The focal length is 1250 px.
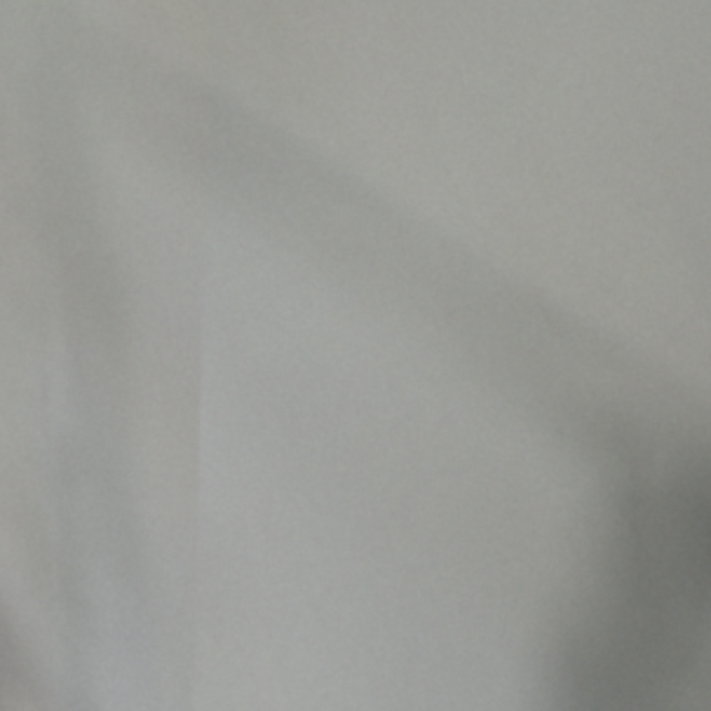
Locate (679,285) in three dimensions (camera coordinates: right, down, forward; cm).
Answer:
(8.9, -2.0, 35.5)

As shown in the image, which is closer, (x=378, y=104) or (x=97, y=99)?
(x=378, y=104)

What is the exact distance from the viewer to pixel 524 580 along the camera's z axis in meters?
0.463

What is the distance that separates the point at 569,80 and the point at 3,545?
25.05 inches

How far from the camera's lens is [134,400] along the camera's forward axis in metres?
0.626

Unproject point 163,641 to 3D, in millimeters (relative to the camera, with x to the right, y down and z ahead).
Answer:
(-111, 163, 729)

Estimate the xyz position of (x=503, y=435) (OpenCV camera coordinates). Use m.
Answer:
(0.049, 0.026, 0.436)

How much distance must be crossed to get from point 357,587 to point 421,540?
0.201 feet

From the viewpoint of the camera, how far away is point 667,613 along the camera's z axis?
0.418m

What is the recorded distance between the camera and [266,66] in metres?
0.439

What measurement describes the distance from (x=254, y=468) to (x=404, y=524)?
0.093m

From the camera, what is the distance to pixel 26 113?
1.908 feet

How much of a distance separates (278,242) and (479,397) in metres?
0.102

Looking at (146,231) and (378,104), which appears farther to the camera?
(146,231)

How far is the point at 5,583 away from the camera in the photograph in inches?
35.32

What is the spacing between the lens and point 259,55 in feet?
1.439

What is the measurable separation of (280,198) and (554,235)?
126mm

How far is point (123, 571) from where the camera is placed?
2.392 feet

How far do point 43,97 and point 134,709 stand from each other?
16.57 inches

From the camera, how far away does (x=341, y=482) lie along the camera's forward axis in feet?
1.711
